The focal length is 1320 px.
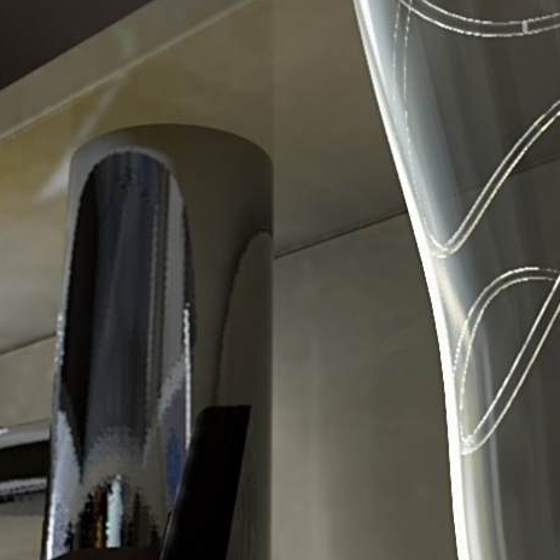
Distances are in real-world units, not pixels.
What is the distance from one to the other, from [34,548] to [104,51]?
11.3 centimetres

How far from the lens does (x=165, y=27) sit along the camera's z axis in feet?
0.897

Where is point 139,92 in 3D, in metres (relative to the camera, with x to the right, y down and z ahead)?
(-0.031, -0.041, 0.292)

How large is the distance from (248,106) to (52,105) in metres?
0.044

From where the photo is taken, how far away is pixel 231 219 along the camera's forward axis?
0.998 feet

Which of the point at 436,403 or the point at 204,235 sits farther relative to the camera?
the point at 436,403

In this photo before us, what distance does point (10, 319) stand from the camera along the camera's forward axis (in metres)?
0.456

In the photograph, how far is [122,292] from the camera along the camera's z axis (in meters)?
0.295

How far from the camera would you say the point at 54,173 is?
0.335 meters

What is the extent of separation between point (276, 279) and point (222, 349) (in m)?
0.100

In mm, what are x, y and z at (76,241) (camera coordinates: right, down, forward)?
(-47, -9, 309)

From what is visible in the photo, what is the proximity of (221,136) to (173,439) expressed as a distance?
72 millimetres

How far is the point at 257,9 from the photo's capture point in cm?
25.7

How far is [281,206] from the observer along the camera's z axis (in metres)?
0.358

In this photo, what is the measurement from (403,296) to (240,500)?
21.9 centimetres

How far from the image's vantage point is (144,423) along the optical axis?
28.5 centimetres

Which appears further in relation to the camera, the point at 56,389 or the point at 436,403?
the point at 436,403

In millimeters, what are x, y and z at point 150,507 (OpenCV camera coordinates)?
(-26, 47, 280)

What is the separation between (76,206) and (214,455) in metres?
0.180

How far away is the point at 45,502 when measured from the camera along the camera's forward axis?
29.9cm
